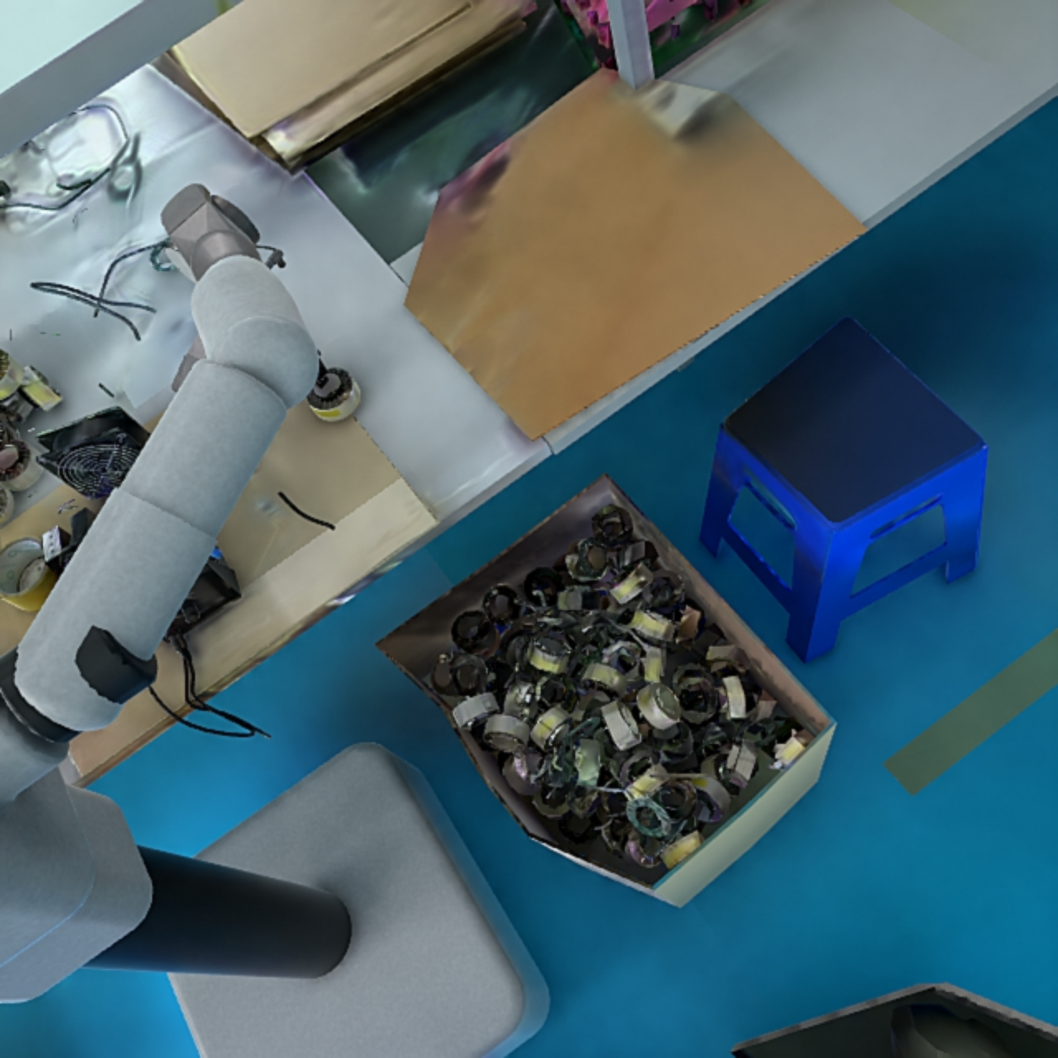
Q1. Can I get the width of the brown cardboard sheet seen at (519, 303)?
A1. 1.8 feet.

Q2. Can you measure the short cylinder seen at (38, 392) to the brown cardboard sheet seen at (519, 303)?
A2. 2.3 feet.

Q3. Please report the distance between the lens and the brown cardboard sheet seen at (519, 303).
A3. 4.5 feet.

